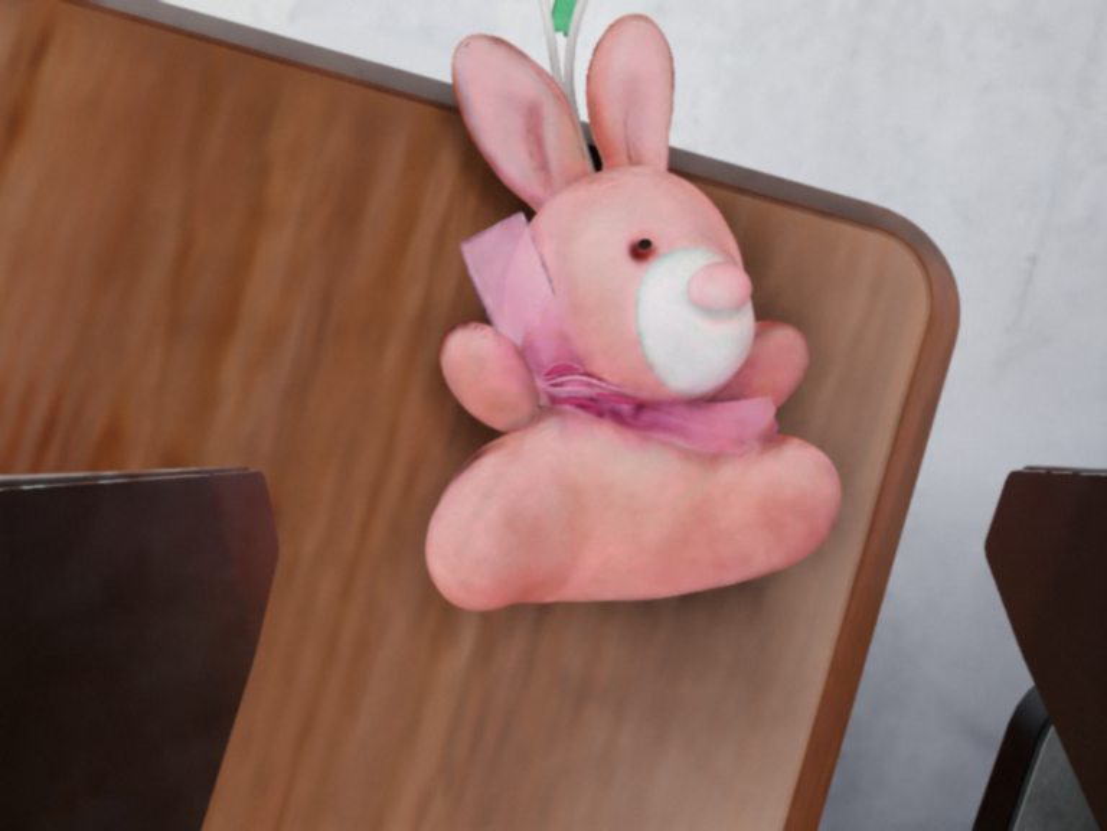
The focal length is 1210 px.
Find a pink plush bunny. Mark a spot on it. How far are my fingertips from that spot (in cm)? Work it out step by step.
Where the fingertips would meet: pixel (634, 505), depth ≈ 12.3 cm
Pink plush bunny: pixel (652, 346), depth ≈ 15.6 cm
Forward = object depth − fingertip depth = 15.6 − 12.3 = 3.3 cm
Right of the fingertips ≈ 0.5 cm
Down from the fingertips ≈ -1.8 cm
Total distance = √(forward² + right² + down²) = √(3.3² + 0.5² + (-1.8)²) = 3.8 cm
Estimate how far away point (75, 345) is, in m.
0.19
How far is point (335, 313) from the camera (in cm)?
18.7
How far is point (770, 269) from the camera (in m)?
0.19
